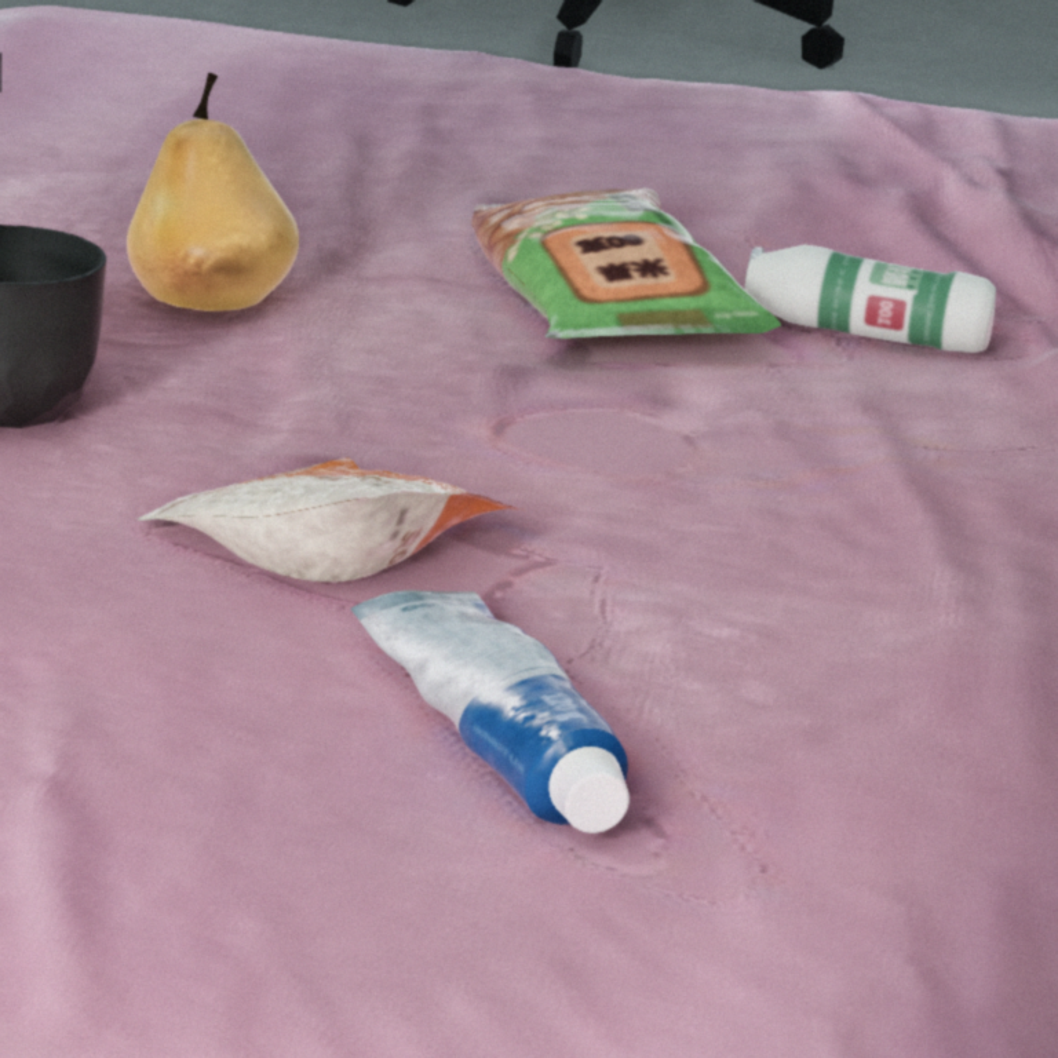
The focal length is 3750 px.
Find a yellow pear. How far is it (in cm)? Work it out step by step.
Location: (203, 239)
Endpoints: (161, 147), (247, 306)
Apparent size = √((247 - 161)² + (306 - 147)²) = 181 px
Real size ≈ 7.9 cm
Depth = focal length · real size / apparent size = 3750 · 7.9 / 181 = 163.7 cm
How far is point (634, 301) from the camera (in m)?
1.66
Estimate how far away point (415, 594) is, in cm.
134.1
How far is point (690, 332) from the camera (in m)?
1.65
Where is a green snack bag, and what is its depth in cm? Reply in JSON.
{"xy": [638, 258], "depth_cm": 168.4}
